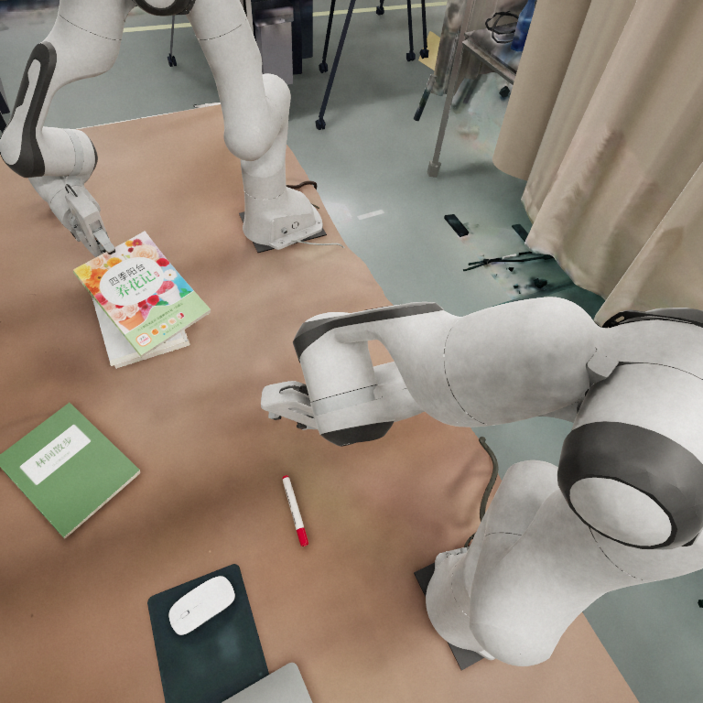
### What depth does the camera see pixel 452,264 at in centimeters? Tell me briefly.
Close to 251.5 cm.

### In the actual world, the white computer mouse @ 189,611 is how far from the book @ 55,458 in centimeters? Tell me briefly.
Just about 42.0 cm.

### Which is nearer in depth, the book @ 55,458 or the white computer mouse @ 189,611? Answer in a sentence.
The white computer mouse is closer.

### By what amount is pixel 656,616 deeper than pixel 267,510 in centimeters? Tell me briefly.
Roughly 62.5 cm farther from the camera.

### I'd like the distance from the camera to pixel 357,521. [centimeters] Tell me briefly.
Roughly 103.3 cm.

